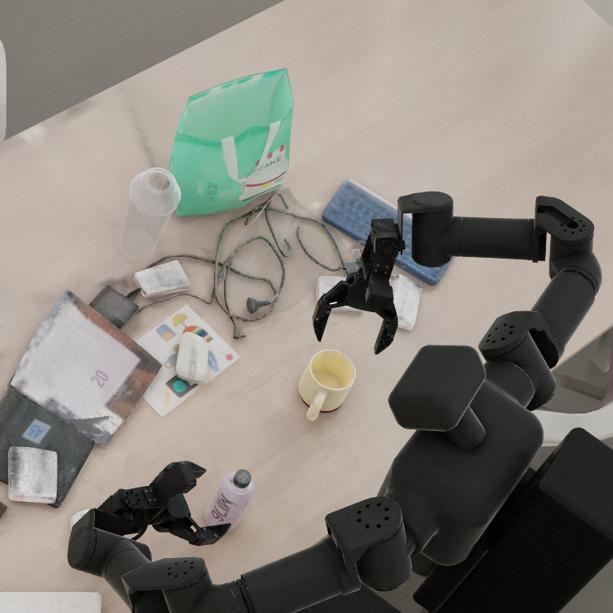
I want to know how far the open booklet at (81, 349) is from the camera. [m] Around 3.41 m.
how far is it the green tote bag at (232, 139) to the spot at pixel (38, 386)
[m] Roughly 0.60 m in a straight line.
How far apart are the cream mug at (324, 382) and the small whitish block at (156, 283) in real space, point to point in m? The distance is about 0.38 m.
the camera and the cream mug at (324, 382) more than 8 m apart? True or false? false
